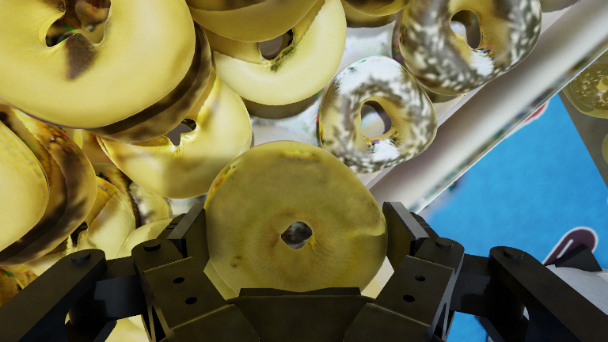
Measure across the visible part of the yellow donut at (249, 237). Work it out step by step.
Physical size ≈ 7.2 cm
Edge pixels: (205, 218), (383, 216)
Size in the image = √((383 - 205)² + (218 - 216)²) = 178 px
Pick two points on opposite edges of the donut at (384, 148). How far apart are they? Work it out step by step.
Physical size ≈ 6.5 cm
Edge pixels: (336, 75), (407, 160)
Size in the image = √((407 - 336)² + (160 - 75)²) = 111 px
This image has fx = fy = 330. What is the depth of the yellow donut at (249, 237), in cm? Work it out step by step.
Distance = focal length · physical size / size in the image = 330 · 7.2 / 178 = 13.3 cm
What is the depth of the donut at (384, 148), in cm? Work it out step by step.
Distance = focal length · physical size / size in the image = 330 · 6.5 / 111 = 19.3 cm
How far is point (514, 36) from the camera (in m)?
0.176
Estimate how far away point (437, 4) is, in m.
0.174
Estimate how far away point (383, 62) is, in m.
0.186
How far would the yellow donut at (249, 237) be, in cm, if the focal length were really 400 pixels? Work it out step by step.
Distance = focal length · physical size / size in the image = 400 · 7.2 / 178 = 16.2 cm
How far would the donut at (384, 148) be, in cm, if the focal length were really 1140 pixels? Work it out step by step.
Distance = focal length · physical size / size in the image = 1140 · 6.5 / 111 = 66.8 cm
